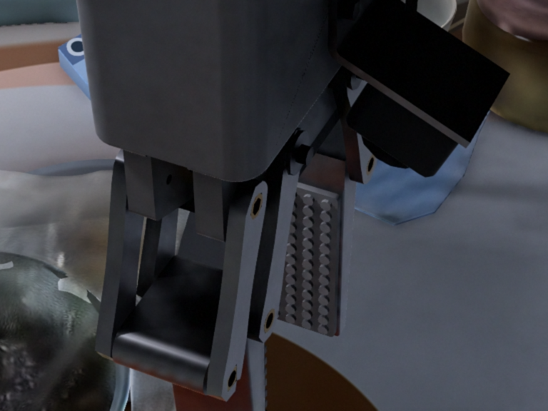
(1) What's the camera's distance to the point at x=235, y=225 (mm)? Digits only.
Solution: 322
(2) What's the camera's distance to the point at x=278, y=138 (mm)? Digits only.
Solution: 313
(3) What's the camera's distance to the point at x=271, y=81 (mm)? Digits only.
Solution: 299
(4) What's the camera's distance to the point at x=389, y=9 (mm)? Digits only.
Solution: 335
